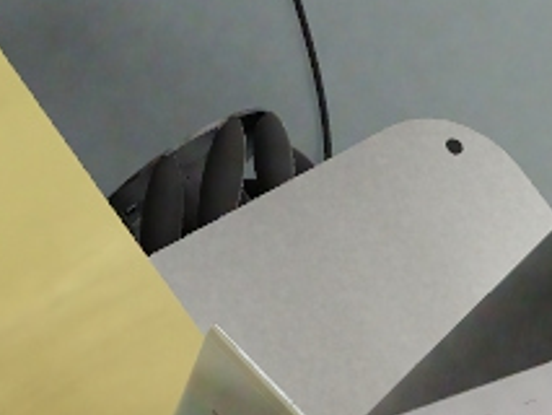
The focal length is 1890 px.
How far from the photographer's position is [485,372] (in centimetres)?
82.6

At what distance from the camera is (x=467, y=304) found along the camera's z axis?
1.219 meters

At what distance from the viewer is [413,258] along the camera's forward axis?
4.007ft

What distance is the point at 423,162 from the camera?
126.0 centimetres

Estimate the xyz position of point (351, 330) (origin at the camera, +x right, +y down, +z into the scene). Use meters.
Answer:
(0.047, 0.077, 1.180)

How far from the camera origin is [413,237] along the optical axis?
1.229m

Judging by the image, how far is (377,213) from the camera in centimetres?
122.8

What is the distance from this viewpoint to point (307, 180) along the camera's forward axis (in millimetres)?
1222

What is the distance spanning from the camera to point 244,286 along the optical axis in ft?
3.838

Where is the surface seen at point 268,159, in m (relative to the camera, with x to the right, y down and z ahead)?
(-0.006, -0.034, 1.351)

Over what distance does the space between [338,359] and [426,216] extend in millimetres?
128

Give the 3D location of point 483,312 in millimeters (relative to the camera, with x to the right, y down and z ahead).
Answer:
(94, 47, 854)

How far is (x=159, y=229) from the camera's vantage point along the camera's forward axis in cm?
132.1
